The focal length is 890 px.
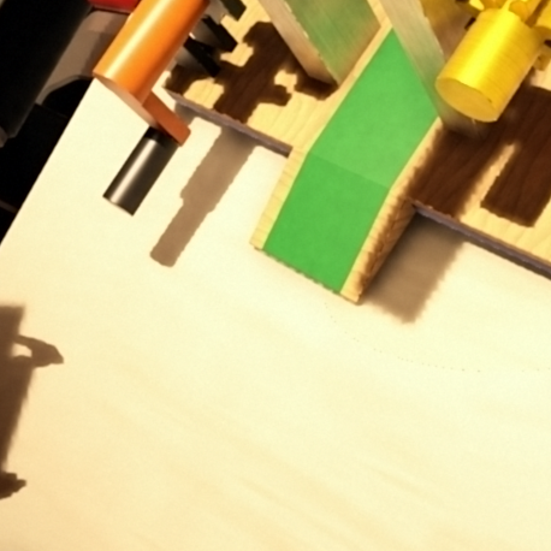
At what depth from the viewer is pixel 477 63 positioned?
20.3 centimetres

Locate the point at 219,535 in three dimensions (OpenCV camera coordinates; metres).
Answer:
(-0.016, 0.075, 0.265)

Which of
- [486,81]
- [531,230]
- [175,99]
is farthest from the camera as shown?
[175,99]

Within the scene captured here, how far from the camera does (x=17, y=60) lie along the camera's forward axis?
1.989 ft

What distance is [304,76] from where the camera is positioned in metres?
0.302

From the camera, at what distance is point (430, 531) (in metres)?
0.240

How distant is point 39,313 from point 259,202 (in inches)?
3.65

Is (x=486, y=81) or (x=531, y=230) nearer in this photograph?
(x=486, y=81)

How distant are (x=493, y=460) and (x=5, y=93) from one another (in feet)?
1.549

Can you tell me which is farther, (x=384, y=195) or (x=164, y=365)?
(x=164, y=365)

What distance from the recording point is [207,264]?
0.304 metres

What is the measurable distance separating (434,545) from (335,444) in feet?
0.129

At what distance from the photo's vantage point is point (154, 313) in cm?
30.6

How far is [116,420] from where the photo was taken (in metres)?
0.295

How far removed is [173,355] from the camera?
29.6cm

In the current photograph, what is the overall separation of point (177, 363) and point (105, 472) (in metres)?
0.041

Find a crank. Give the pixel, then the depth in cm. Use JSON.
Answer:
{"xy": [135, 80], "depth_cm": 25.6}

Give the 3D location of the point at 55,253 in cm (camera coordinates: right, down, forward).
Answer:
(-8.3, -0.8, 33.6)
